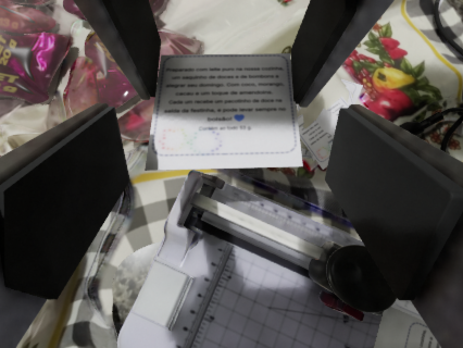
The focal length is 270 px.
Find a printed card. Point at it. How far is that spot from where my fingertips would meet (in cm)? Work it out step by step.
Where the fingertips would meet: pixel (228, 145), depth ≈ 9.5 cm
Printed card: pixel (253, 90), depth ≈ 11.8 cm
Ahead = object depth - fingertip depth = 11.8 - 9.5 = 2.3 cm
Right of the fingertips ≈ 1.1 cm
Down from the fingertips ≈ -2.7 cm
Distance = √(ahead² + right² + down²) = √(2.3² + 1.1² + (-2.7)²) = 3.7 cm
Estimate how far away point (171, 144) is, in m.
0.108
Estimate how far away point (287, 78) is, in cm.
12.1
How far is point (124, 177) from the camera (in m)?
0.096
